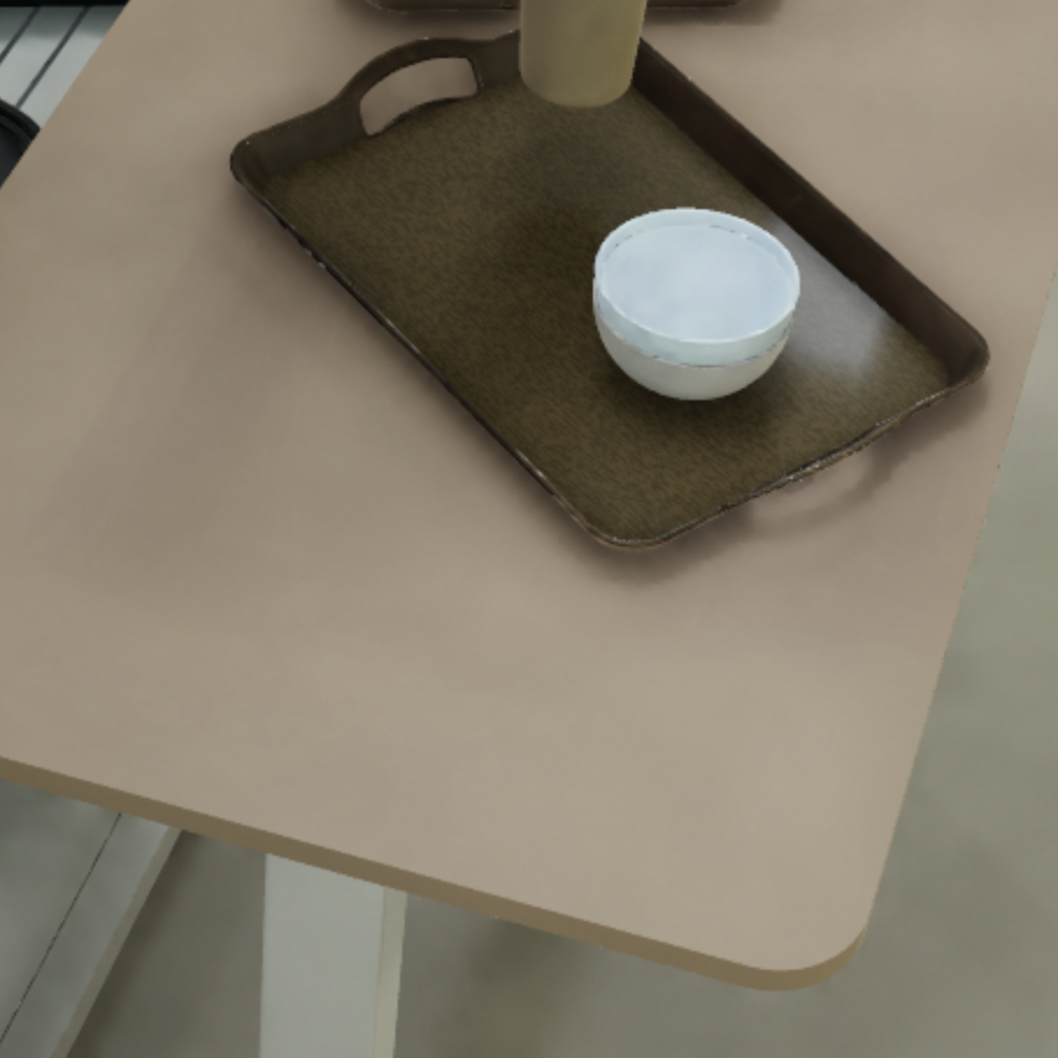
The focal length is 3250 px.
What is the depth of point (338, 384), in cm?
180.7
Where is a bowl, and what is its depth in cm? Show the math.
Location: (694, 270)
Edge pixels: (595, 287), (799, 287)
Apparent size = 799 - 595 = 204 px
Real size: about 11.5 cm
Distance = focal length * real size / apparent size = 3250 * 11.5 / 204 = 183.2 cm
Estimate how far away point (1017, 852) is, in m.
2.796
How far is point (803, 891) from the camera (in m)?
1.603
